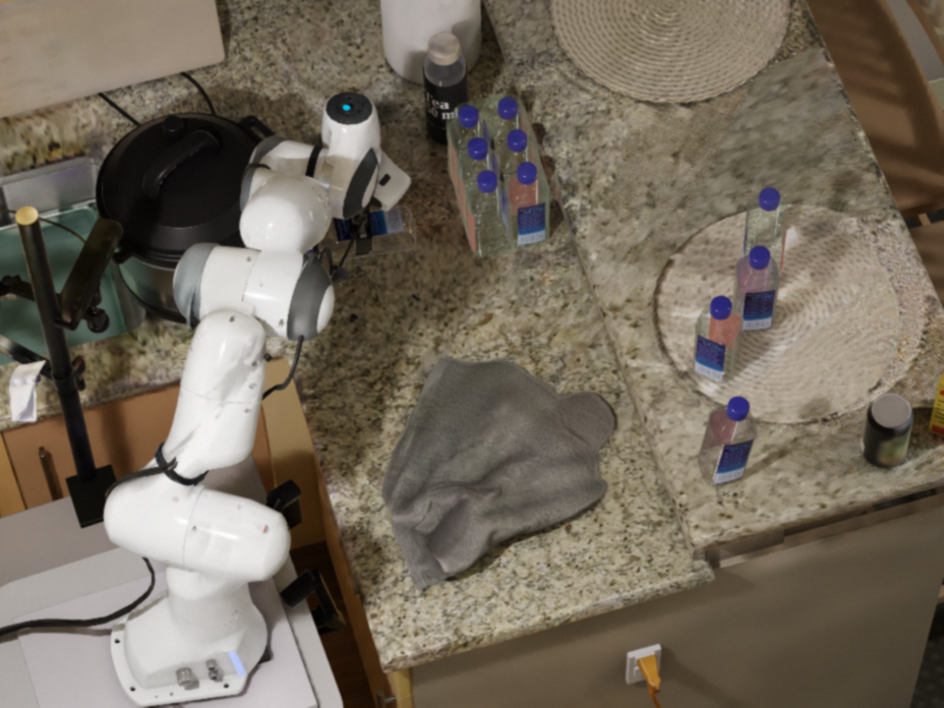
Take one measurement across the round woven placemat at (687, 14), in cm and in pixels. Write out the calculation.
Physical size ≈ 37.7 cm
Endpoints: (551, 14), (789, 14)
Size in the image = 789 - 551 = 238 px
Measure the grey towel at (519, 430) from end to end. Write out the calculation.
Physical size ≈ 36.6 cm
Endpoints: (383, 499), (594, 393)
Size in the image = √((594 - 383)² + (499 - 393)²) = 236 px
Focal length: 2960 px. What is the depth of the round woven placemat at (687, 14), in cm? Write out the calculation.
Distance = focal length × physical size / size in the image = 2960 × 37.7 / 238 = 468.9 cm
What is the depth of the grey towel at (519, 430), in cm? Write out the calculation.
Distance = focal length × physical size / size in the image = 2960 × 36.6 / 236 = 459.1 cm
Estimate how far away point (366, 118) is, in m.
4.29
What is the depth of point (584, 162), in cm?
456.5
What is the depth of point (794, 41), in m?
4.67
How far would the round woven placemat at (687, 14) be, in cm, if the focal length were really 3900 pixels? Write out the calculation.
Distance = focal length × physical size / size in the image = 3900 × 37.7 / 238 = 617.8 cm
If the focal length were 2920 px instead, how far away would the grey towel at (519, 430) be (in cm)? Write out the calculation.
Distance = focal length × physical size / size in the image = 2920 × 36.6 / 236 = 452.8 cm
